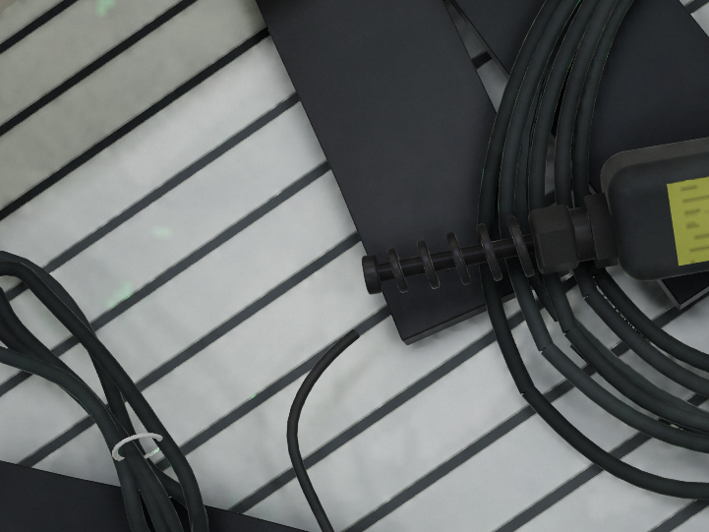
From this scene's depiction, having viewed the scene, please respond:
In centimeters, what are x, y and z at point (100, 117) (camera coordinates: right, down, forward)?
(-9.9, -5.8, 65.1)

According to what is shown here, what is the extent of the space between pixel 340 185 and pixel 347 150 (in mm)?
13

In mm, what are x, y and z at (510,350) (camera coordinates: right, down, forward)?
(55, 30, 590)

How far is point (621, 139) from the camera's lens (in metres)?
0.593

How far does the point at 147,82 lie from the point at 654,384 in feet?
0.751

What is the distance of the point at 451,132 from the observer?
0.609m

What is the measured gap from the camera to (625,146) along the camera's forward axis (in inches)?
23.32

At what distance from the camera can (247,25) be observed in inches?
25.53

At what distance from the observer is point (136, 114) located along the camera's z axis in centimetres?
64.9

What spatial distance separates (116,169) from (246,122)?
0.054 m

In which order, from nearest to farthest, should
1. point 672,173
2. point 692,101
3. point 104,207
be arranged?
point 672,173 < point 692,101 < point 104,207

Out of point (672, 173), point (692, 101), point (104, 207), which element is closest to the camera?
point (672, 173)

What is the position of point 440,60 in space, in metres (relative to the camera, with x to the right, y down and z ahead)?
(0.032, -0.076, 0.615)

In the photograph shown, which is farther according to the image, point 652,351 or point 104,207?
point 104,207

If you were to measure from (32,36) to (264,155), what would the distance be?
0.110 m

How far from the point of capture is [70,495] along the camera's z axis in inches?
23.55

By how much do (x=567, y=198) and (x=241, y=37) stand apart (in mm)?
150

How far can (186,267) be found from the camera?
24.89 inches

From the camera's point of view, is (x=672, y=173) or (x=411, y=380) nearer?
(x=672, y=173)

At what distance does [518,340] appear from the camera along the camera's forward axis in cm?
60.2

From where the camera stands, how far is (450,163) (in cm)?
60.7

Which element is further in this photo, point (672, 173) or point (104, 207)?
point (104, 207)

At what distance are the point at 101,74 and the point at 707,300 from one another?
9.82 inches
